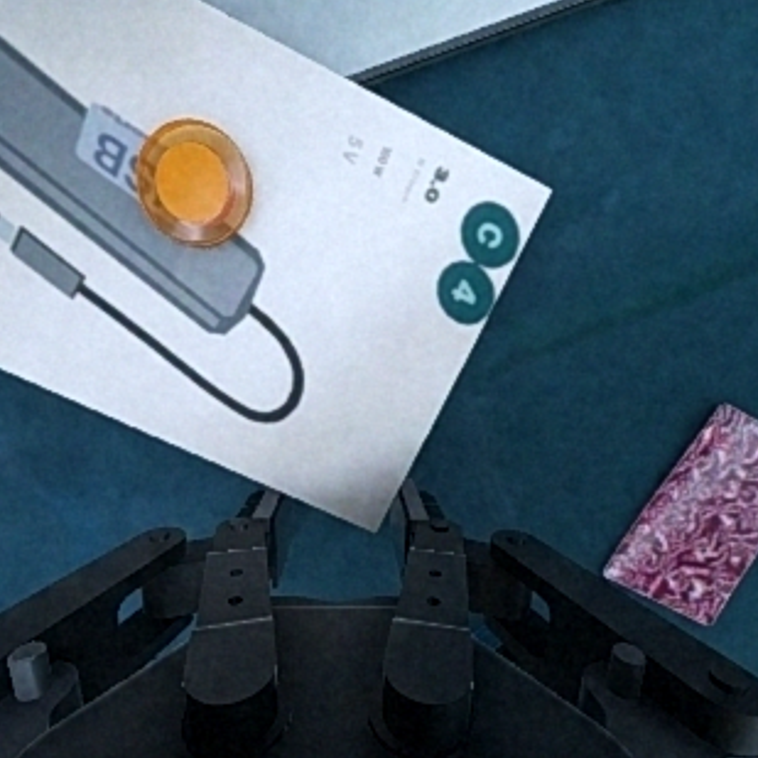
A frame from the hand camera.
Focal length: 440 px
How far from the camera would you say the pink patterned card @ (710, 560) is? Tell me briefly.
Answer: Around 0.194 meters.
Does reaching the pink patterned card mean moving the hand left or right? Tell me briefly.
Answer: It's right for the pink patterned card.
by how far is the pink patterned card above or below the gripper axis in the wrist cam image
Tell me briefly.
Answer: It's 0.039 meters down.
